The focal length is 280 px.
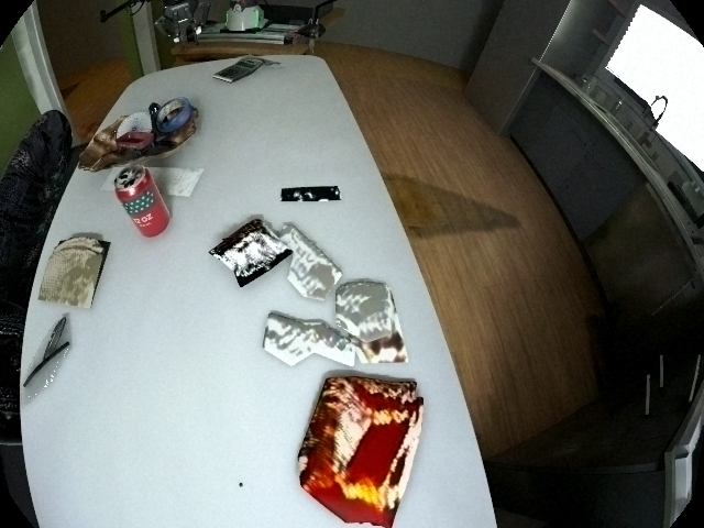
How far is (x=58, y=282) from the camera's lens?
0.317 metres

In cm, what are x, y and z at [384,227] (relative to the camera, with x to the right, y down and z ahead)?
(5.8, -6.5, 50.0)

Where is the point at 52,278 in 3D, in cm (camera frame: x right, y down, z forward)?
(-55.4, 2.7, 31.5)

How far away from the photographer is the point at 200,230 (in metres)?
0.433

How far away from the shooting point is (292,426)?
316 millimetres

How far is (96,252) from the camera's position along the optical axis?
359mm

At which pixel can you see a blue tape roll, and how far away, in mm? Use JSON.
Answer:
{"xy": [162, 125], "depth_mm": 483}

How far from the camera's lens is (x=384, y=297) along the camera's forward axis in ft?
1.385

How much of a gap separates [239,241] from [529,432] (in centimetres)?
145.8

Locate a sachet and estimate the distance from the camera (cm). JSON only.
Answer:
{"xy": [278, 337], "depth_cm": 36.7}

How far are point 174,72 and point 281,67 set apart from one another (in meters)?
0.411

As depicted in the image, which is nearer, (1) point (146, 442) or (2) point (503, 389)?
(1) point (146, 442)

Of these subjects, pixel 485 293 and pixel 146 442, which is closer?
pixel 146 442

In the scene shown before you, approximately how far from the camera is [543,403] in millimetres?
1095

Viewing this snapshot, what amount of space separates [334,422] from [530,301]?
1.492 metres

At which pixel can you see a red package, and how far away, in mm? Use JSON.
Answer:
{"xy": [358, 485], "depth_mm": 277}

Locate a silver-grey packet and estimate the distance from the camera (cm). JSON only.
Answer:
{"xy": [354, 315], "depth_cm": 39.9}

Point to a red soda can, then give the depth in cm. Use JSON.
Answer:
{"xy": [141, 199], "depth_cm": 33.4}

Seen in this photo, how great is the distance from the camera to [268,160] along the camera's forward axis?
0.540 m

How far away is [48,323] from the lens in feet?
0.937

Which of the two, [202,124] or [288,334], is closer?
[288,334]

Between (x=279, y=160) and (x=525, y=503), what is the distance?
4.052 feet

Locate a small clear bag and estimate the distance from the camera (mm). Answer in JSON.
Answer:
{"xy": [58, 344], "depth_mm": 271}
